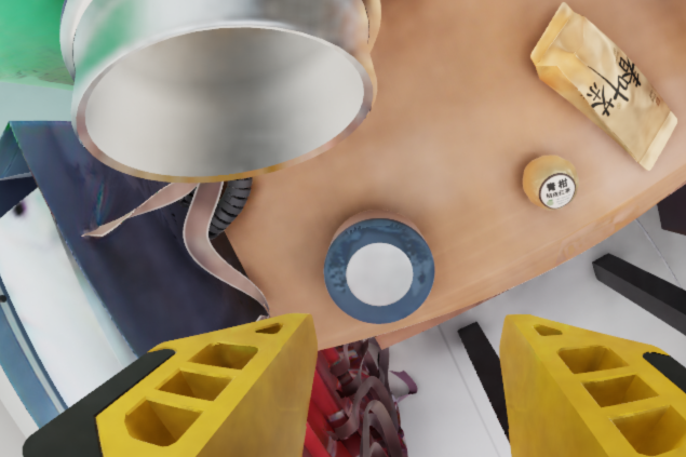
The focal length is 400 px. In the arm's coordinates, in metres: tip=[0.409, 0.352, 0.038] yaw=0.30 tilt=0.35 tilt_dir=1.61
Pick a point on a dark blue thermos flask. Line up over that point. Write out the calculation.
Dark blue thermos flask: at (246, 83)
Spot straight below the gripper: (385, 225)
Offset right in the image ≈ -0.042 m
Offset up in the image ≈ 0.062 m
Image right, in the arm's axes = (cos(yaw), sin(yaw)) = (cos(0.30), sin(0.30)) = (0.955, 0.296)
Image up, in the arm's axes = (-sin(yaw), cos(yaw)) = (-0.296, 0.955)
Move = offset right × image right + offset up × image up = -0.042 × (0.955, 0.296) + 0.062 × (-0.296, 0.955) = (-0.058, 0.047) m
Goal = tip + move = (0.409, 0.352) + (-0.058, 0.047) = (0.351, 0.399) m
Distance to move = √((-0.058)² + 0.047²) = 0.075 m
Lined up before the move (within 0.02 m)? 0.075 ≥ 0.02, so no
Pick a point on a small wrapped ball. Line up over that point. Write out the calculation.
Small wrapped ball: at (556, 175)
Spot straight below the gripper: (385, 225)
Offset right in the image ≈ 0.103 m
Offset up in the image ≈ 0.028 m
Image right, in the arm's axes = (cos(yaw), sin(yaw)) = (cos(0.30), sin(0.30)) = (0.955, 0.296)
Image up, in the arm's axes = (-sin(yaw), cos(yaw)) = (-0.296, 0.955)
Move = offset right × image right + offset up × image up = 0.103 × (0.955, 0.296) + 0.028 × (-0.296, 0.955) = (0.090, 0.057) m
Goal = tip + move = (0.409, 0.352) + (0.090, 0.057) = (0.499, 0.409) m
Distance to move = √(0.090² + 0.057²) = 0.107 m
Lined up before the move (within 0.02 m)? 0.107 ≥ 0.02, so no
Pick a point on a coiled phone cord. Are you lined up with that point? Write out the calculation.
Coiled phone cord: at (224, 209)
Spot straight below the gripper: (385, 225)
Offset right in the image ≈ -0.100 m
Offset up in the image ≈ 0.008 m
Image right, in the arm's axes = (cos(yaw), sin(yaw)) = (cos(0.30), sin(0.30)) = (0.955, 0.296)
Image up, in the arm's axes = (-sin(yaw), cos(yaw)) = (-0.296, 0.955)
Move = offset right × image right + offset up × image up = -0.100 × (0.955, 0.296) + 0.008 × (-0.296, 0.955) = (-0.098, -0.022) m
Goal = tip + move = (0.409, 0.352) + (-0.098, -0.022) = (0.311, 0.330) m
Distance to move = √((-0.098)² + (-0.022)²) = 0.100 m
Lined up (within 0.02 m)? 0.100 ≥ 0.02, so no
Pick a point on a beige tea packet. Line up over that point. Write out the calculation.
Beige tea packet: at (599, 91)
Spot straight below the gripper: (385, 225)
Offset right in the image ≈ 0.141 m
Offset up in the image ≈ 0.082 m
Image right, in the arm's axes = (cos(yaw), sin(yaw)) = (cos(0.30), sin(0.30)) = (0.955, 0.296)
Image up, in the arm's axes = (-sin(yaw), cos(yaw)) = (-0.296, 0.955)
Move = offset right × image right + offset up × image up = 0.141 × (0.955, 0.296) + 0.082 × (-0.296, 0.955) = (0.110, 0.120) m
Goal = tip + move = (0.409, 0.352) + (0.110, 0.120) = (0.519, 0.472) m
Distance to move = √(0.110² + 0.120²) = 0.163 m
Lined up before the move (within 0.02 m)? 0.163 ≥ 0.02, so no
